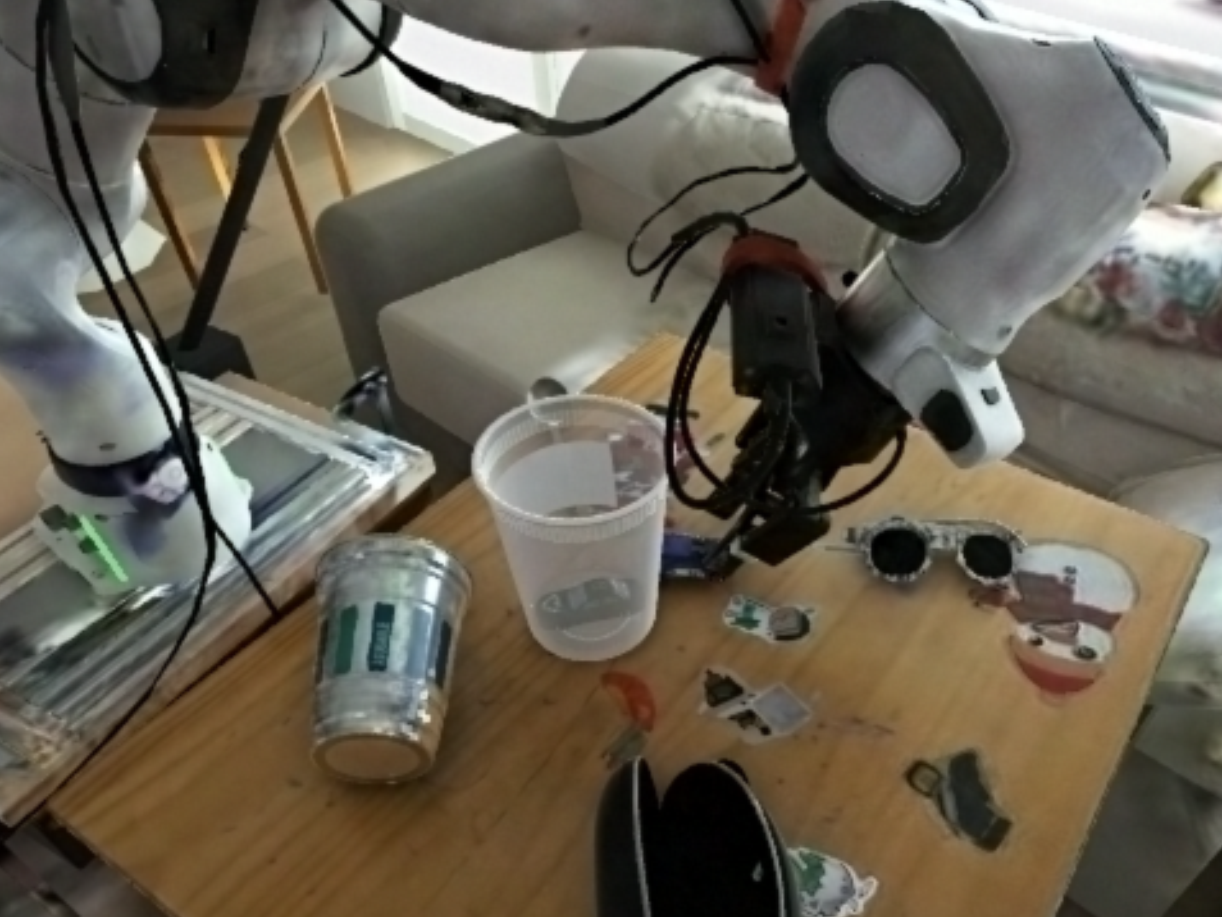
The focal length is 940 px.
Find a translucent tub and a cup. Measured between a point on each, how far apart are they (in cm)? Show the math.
Translucent tub: pixel (595, 569), depth ≈ 53.8 cm
Cup: pixel (365, 639), depth ≈ 52.1 cm
Offset across the image ≈ 13.2 cm
Depth offset = 53.8 - 52.1 = 1.7 cm
Distance = √(offset across the image² + depth offset²) = √(13.2² + 1.7²) = 13.3 cm
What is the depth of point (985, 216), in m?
0.46
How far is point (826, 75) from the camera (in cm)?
43.9
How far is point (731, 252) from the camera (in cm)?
52.2
